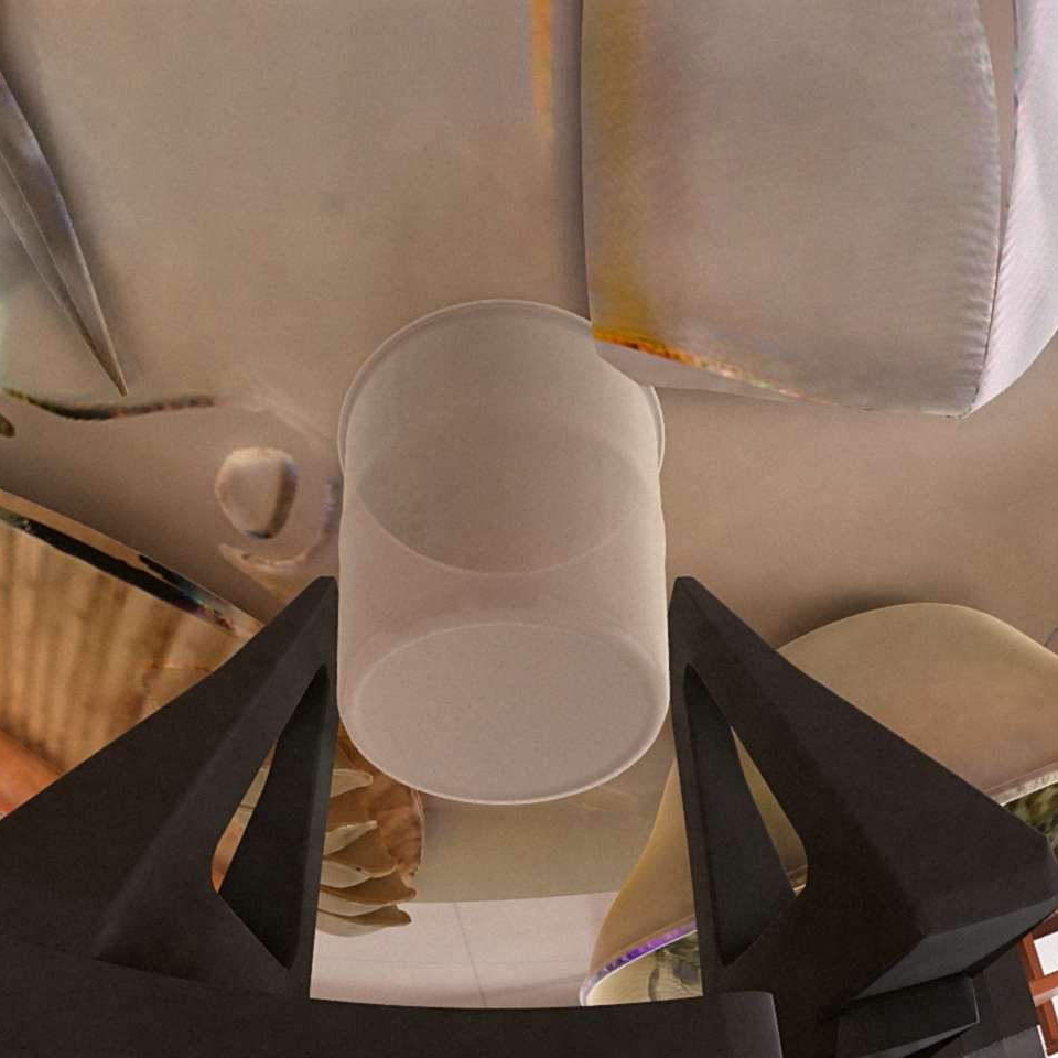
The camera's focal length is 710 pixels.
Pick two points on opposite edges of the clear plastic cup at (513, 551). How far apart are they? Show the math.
True span ≈ 5.3 cm
Edge pixels: (338, 551), (665, 551)
Apparent span = 665 - 338 = 327 px
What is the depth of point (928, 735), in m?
0.12
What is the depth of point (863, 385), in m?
0.10
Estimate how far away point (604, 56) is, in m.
0.10
